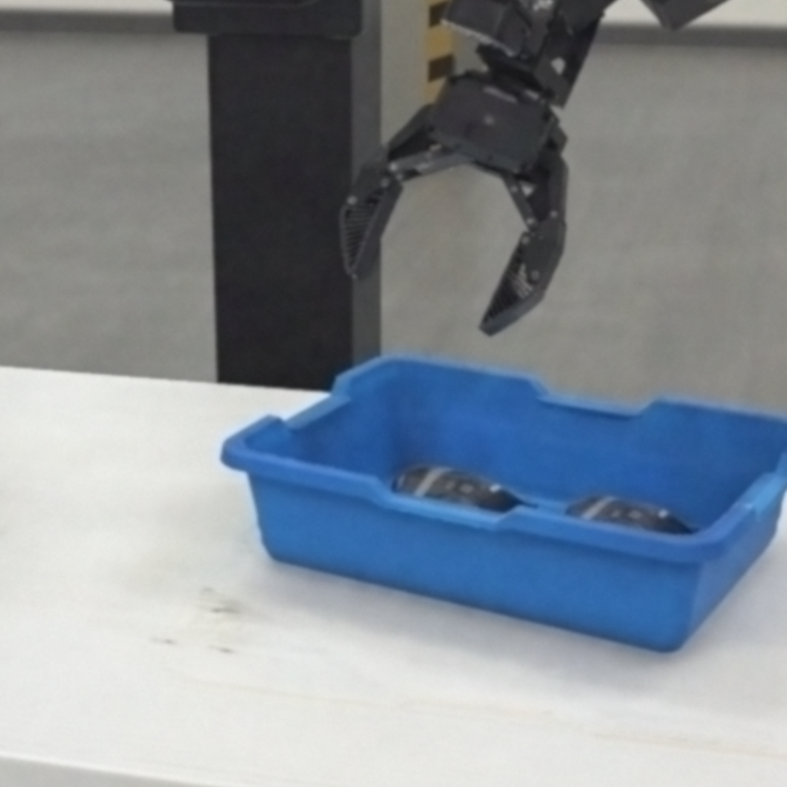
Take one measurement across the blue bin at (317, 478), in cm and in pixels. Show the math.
True span ≈ 33.7 cm
Opposite edges: (220, 452), (771, 542)
Apparent span = √((771 − 220)² + (542 − 452)²) = 558 px
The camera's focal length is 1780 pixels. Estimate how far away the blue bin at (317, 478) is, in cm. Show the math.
Distance = focal length × true span / apparent span = 1780 × 33.7 / 558 = 107.5 cm
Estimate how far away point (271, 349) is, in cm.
184.9
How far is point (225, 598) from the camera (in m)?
1.07
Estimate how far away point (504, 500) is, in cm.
115.3
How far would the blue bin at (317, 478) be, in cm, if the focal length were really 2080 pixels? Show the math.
Distance = focal length × true span / apparent span = 2080 × 33.7 / 558 = 125.6 cm
